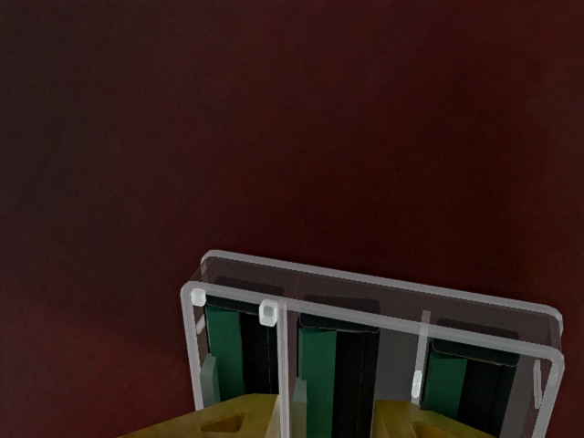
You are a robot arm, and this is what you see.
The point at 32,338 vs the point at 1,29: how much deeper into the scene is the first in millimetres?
33
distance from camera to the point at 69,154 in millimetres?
93
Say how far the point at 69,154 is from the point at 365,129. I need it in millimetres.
45
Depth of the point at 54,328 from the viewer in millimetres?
115
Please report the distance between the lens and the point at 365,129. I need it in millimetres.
76
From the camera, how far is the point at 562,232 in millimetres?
75
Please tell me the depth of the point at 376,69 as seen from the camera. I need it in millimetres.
72
